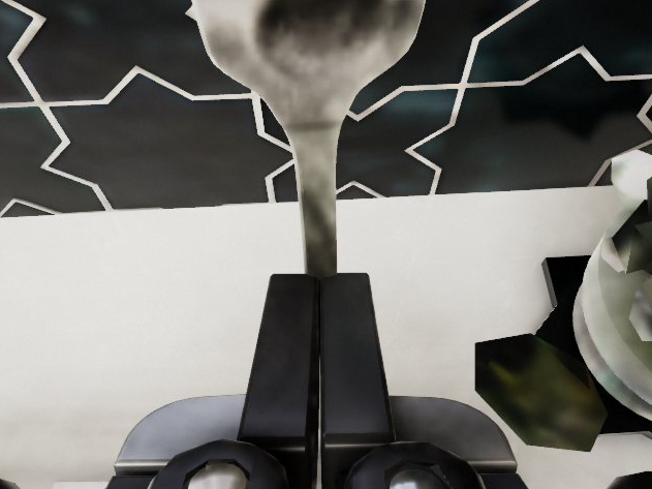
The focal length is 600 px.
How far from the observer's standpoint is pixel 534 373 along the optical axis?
0.571 feet

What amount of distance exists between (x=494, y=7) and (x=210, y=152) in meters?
0.170

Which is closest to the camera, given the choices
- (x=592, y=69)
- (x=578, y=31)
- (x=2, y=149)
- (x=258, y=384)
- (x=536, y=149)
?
(x=258, y=384)

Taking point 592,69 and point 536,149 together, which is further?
point 536,149

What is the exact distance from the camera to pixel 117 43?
269mm

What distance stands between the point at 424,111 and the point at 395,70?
0.037 metres

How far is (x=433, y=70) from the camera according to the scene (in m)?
0.297

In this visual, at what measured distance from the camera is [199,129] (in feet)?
1.068

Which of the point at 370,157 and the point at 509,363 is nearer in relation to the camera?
the point at 509,363

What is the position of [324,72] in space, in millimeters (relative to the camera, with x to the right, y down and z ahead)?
(0, -22, 75)

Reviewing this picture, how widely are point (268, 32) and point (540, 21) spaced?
0.792ft

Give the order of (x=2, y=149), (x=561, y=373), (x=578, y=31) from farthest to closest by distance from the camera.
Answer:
(x=2, y=149)
(x=578, y=31)
(x=561, y=373)

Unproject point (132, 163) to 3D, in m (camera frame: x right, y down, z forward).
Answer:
(-0.113, -0.047, 0.349)

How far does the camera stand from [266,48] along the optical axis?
0.071 m

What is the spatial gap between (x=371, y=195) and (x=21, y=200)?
0.223 meters

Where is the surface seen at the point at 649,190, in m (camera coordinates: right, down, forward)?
(0.121, -0.020, 0.223)

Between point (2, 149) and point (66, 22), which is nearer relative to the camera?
point (66, 22)

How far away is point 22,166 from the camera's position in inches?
13.60

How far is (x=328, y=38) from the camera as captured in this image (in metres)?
0.072

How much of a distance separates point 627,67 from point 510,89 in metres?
0.058

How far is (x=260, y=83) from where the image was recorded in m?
0.074

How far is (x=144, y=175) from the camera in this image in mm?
360

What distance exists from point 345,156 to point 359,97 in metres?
0.051
